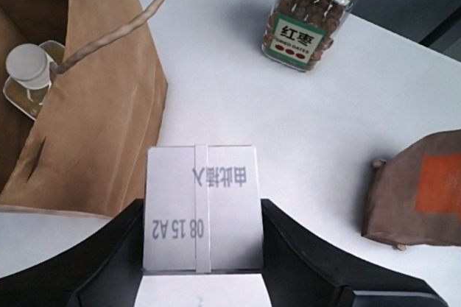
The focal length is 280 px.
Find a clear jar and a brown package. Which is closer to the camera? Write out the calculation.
Clear jar: pixel (302, 43), depth ~ 36.9 cm
Brown package: pixel (435, 210), depth ~ 27.3 cm
Comparison: 27.3 < 36.9
Closer: brown package
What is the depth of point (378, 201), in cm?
35.7
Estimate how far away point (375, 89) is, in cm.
41.7
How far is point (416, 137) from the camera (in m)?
0.400
